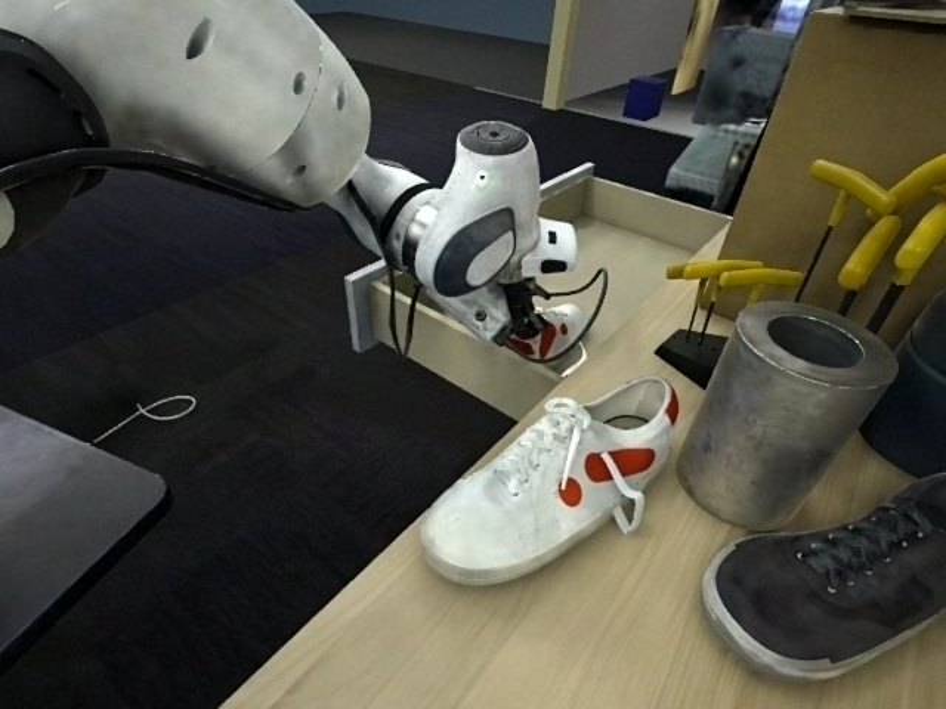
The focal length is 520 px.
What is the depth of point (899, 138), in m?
0.472
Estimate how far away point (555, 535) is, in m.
0.375
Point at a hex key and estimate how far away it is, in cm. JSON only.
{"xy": [761, 279], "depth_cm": 49.8}
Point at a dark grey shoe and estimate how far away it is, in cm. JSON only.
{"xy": [778, 610], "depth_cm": 32.6}
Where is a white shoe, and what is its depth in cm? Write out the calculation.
Location: (540, 479)
Endpoints: (421, 533), (673, 433)
Size in pixels = √((673 − 421)² + (533 − 433)²) = 271 px
Actual size ≈ 21.8 cm
Distance = focal length × actual size ÷ size in pixels = 520 × 21.8 ÷ 271 = 41.8 cm
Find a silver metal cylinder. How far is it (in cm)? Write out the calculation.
Location: (742, 452)
Endpoints: (700, 506), (840, 314)
Size in pixels = √((840 − 700)² + (506 − 314)²) = 238 px
Actual size ≈ 18.0 cm
Distance = focal length × actual size ÷ size in pixels = 520 × 18.0 ÷ 238 = 39.3 cm
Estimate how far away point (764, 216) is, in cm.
57.2
